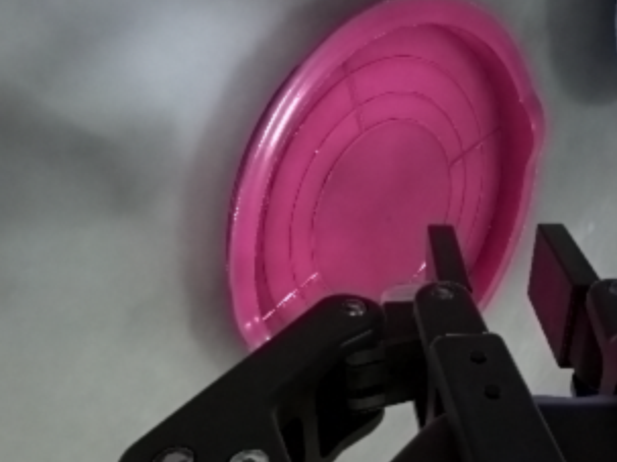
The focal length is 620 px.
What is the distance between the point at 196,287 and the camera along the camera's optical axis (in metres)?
0.223

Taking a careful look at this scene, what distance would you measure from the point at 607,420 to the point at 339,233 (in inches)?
6.90

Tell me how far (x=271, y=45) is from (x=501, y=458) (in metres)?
0.171

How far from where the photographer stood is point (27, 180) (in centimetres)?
18.1

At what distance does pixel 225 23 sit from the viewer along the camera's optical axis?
0.665ft

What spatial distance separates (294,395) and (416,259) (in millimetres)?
202

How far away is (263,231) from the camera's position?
0.758 ft

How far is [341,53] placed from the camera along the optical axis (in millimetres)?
211

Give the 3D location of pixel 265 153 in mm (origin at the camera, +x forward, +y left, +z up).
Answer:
(204, 12, 23)

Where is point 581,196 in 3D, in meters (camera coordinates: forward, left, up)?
(0.382, -0.173, 0.022)

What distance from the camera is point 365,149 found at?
0.826 feet

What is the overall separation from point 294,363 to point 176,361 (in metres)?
0.135

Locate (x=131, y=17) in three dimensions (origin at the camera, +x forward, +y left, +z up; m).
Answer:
(0.186, 0.046, 0.056)

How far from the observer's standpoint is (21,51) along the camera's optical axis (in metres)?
0.172

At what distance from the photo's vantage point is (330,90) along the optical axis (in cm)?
23.1

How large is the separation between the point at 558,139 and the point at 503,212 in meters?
0.063

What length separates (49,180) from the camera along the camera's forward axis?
0.184 m
